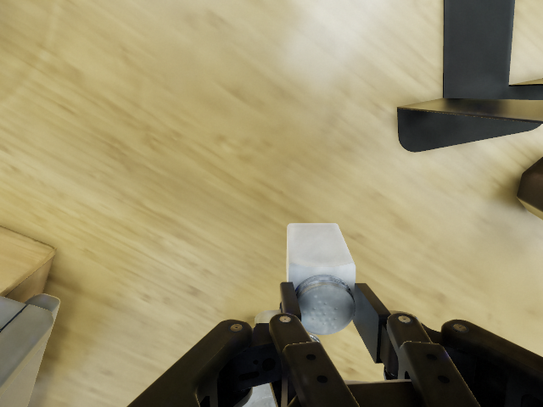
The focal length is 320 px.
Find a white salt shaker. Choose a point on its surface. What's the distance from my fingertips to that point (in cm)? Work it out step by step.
Where the fingertips would meet: pixel (321, 298), depth ≈ 16.7 cm
White salt shaker: pixel (313, 259), depth ≈ 16.7 cm
Ahead = object depth - fingertip depth = 16.7 - 16.7 = 0.0 cm
Right of the fingertips ≈ -0.4 cm
Down from the fingertips ≈ -2.1 cm
Distance = sqrt(ahead^2 + right^2 + down^2) = sqrt(0.0^2 + (-0.4)^2 + (-2.1)^2) = 2.1 cm
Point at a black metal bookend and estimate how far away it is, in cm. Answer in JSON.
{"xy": [515, 107], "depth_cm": 14.9}
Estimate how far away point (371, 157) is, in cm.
25.7
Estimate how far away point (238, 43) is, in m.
0.225
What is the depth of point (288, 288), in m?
0.153
